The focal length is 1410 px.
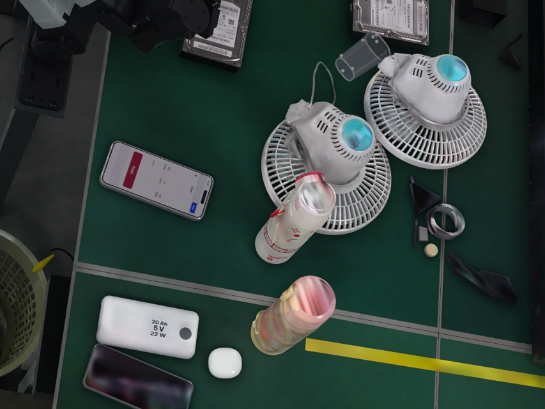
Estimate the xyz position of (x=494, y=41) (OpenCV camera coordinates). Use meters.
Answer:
(0.402, -0.296, 2.547)

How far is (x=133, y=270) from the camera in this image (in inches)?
85.93

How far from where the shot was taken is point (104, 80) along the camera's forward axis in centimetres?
227.6

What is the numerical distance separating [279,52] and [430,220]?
1.258 feet

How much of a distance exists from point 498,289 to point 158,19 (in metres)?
0.751

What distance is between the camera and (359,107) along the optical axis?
7.908 feet

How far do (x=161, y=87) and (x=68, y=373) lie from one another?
19.82 inches

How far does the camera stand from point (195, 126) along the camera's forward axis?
90.53 inches

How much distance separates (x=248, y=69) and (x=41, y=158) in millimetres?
779

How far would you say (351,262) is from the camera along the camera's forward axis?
2306 mm

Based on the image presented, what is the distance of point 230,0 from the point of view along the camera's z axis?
2.370m

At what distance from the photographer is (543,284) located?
2356mm

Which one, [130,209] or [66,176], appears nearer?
[130,209]

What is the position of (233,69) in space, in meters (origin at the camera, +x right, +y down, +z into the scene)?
(-0.065, -0.224, 2.345)

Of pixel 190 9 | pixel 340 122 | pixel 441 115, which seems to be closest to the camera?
pixel 190 9

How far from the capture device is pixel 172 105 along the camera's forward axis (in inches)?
90.54

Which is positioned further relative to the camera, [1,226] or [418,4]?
[1,226]
